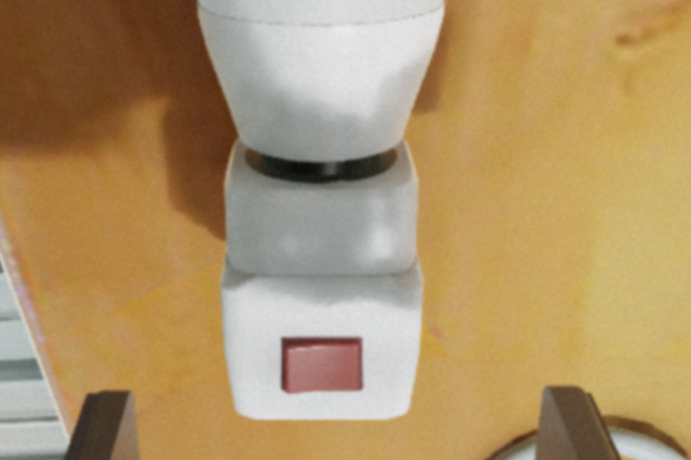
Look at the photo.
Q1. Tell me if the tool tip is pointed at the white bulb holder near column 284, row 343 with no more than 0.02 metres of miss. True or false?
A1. True

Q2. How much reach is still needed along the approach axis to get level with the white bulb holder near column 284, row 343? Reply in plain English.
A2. I'd say 0.024 metres.

